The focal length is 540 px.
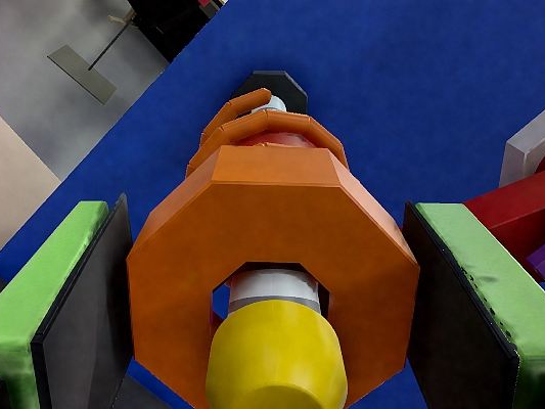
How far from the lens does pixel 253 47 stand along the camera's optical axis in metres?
0.184

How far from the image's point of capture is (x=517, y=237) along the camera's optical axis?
105 millimetres

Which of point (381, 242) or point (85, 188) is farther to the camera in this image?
point (85, 188)

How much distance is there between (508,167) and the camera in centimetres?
12.2

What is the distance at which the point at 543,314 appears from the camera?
2.13 inches

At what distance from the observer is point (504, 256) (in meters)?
0.065

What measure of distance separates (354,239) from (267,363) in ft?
0.069

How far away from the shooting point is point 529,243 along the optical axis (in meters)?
0.106

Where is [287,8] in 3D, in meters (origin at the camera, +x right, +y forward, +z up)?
(0.005, 0.179, 0.065)

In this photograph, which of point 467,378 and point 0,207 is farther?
point 0,207

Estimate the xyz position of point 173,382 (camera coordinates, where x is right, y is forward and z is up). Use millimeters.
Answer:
(-14, 74, -25)

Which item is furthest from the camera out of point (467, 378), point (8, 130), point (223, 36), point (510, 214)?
point (8, 130)

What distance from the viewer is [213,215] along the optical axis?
0.065 meters

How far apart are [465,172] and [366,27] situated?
0.065 meters

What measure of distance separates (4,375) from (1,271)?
0.189 meters

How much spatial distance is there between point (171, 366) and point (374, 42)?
143mm

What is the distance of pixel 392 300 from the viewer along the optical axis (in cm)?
7.0

